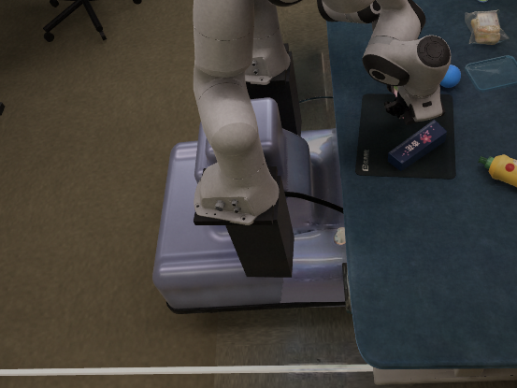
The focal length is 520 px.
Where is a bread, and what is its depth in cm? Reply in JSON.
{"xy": [489, 35], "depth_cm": 153.1}
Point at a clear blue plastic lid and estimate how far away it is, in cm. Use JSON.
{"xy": [485, 73], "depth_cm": 148.9}
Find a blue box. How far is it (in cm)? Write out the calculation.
Location: (409, 146)
Opposite edges: (391, 164), (443, 127)
Size in pixels = √((443 - 391)² + (164 - 127)²) = 64 px
Real size ≈ 16.3 cm
Depth = focal length · real size / size in pixels = 520 · 16.3 / 64 = 132.4 cm
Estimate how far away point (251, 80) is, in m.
1.601
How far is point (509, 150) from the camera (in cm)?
133.0
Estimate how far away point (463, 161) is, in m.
1.334
